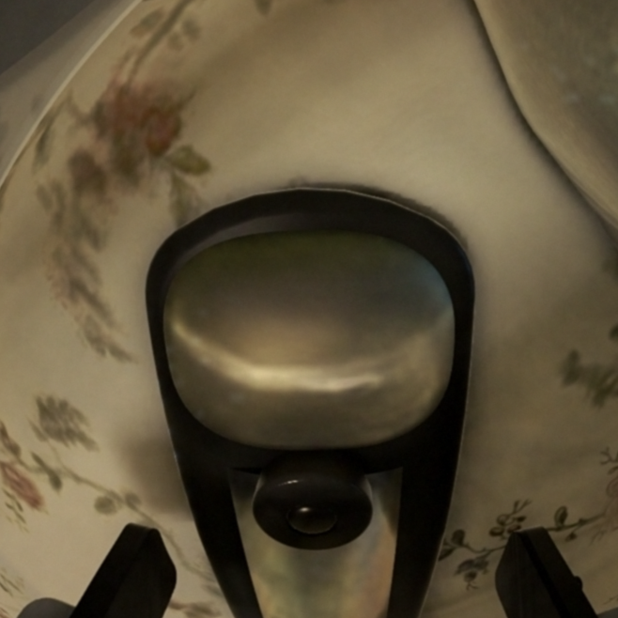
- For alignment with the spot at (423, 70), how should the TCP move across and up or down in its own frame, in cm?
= 1.8 to the right and 10.3 up
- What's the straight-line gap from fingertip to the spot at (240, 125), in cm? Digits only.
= 9.3
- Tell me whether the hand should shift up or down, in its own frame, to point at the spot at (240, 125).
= up
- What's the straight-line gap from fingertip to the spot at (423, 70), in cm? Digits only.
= 10.5
